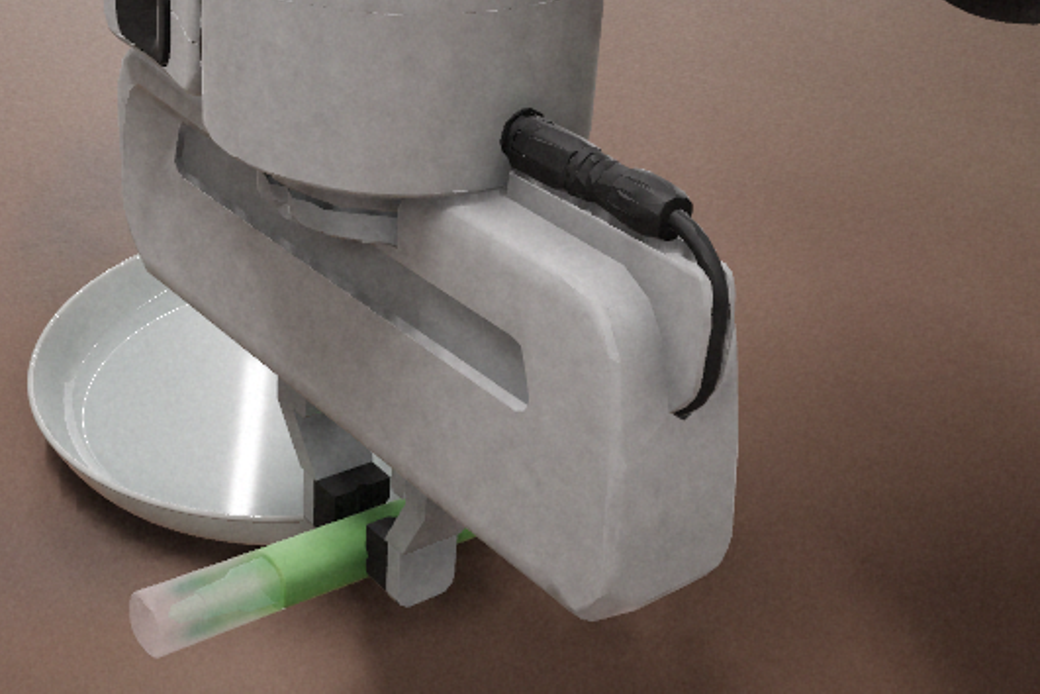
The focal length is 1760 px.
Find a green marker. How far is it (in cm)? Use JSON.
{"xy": [343, 540], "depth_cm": 44.1}
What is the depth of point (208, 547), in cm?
54.4
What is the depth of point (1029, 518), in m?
0.528
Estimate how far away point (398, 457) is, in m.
0.399
